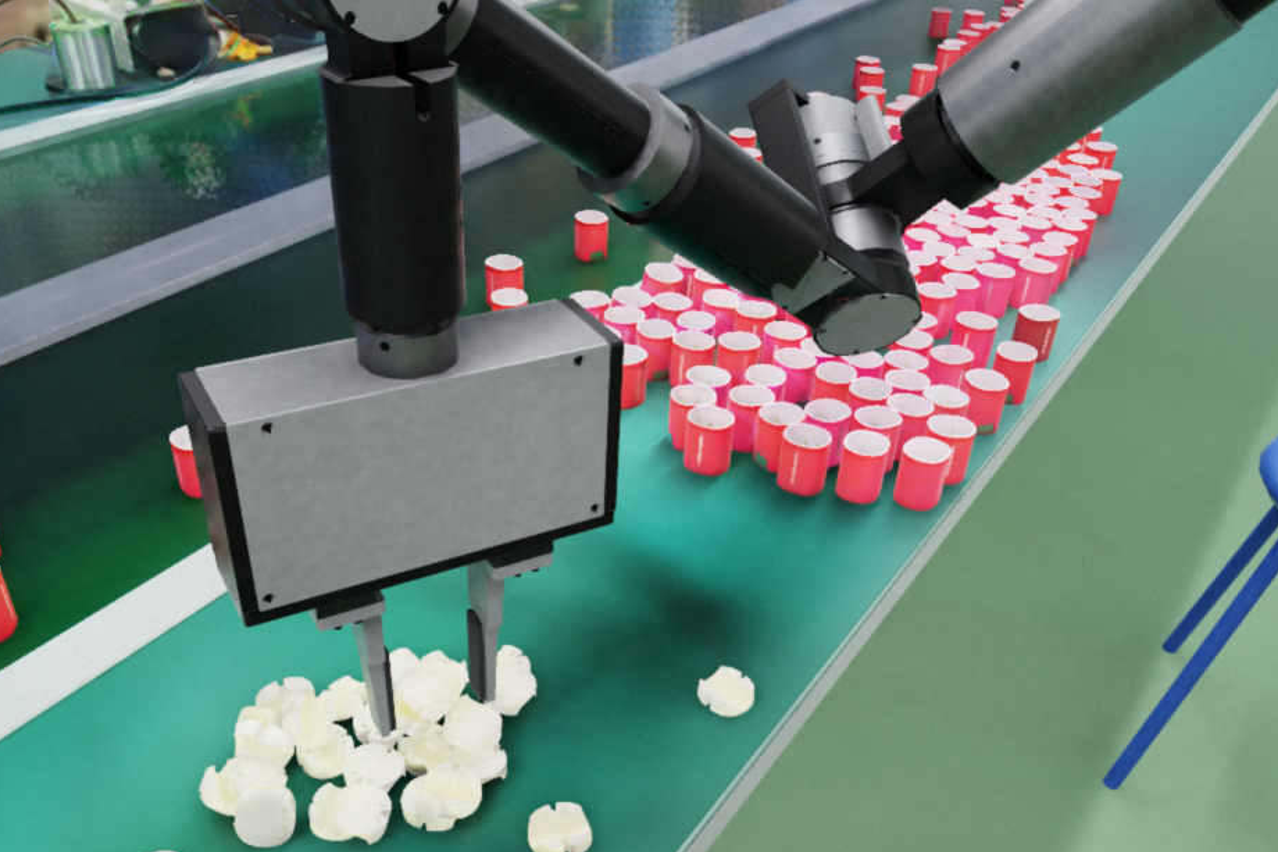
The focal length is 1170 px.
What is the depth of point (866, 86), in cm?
139.6
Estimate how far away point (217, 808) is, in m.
0.505
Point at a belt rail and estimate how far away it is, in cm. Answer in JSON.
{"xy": [191, 585], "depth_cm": 64.8}
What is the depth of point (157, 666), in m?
0.599
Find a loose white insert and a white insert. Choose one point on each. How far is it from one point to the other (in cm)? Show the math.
Loose white insert: pixel (472, 719), depth ≈ 55.1 cm
White insert: pixel (314, 724), depth ≈ 55.1 cm
Difference in the image plane ≈ 7.4 cm
Depth difference = 55.1 − 55.1 = 0.0 cm
Straight-line distance = √(difference in the image plane² + depth difference²) = √(7.4² + 0.0²) = 7.4 cm
